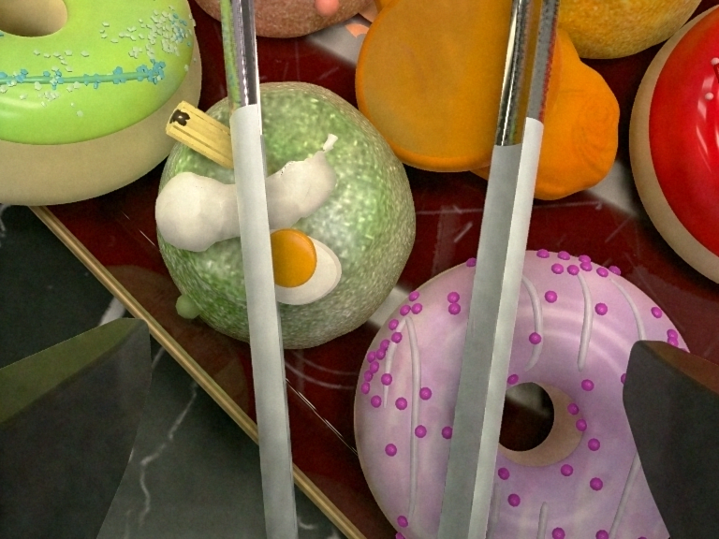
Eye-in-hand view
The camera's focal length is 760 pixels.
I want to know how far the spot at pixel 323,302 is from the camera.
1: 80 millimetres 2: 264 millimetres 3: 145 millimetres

3: 145 millimetres

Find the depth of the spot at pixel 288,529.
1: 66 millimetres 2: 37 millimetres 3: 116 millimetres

3: 116 millimetres

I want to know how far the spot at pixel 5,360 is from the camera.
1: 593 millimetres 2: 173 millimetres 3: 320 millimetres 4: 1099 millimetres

2: 173 millimetres

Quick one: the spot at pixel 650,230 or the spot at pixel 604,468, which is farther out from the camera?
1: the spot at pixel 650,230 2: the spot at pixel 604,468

1: the spot at pixel 650,230

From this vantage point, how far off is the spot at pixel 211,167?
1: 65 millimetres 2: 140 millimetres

2: 140 millimetres

